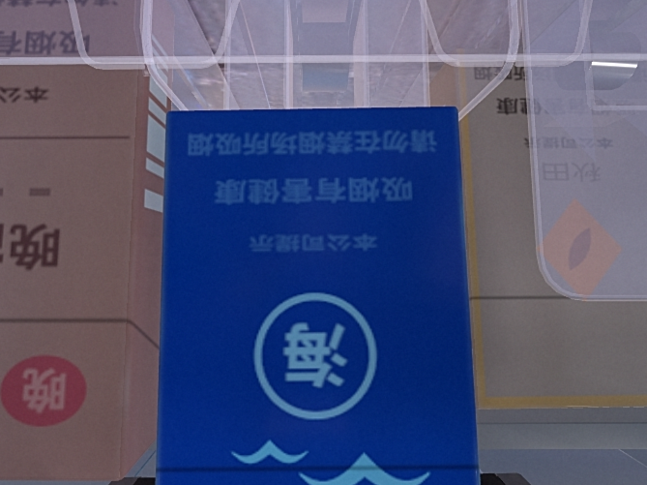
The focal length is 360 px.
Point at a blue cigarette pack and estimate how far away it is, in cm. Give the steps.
Location: (375, 438)
Edge pixels: (159, 349), (471, 349)
Apparent span = 471 - 159 = 312 px
Physical span ≈ 5.4 cm
Distance = focal length * physical span / apparent span = 360 * 5.4 / 312 = 6.2 cm
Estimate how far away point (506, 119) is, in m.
0.091
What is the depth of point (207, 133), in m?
0.068
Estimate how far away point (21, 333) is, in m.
0.059
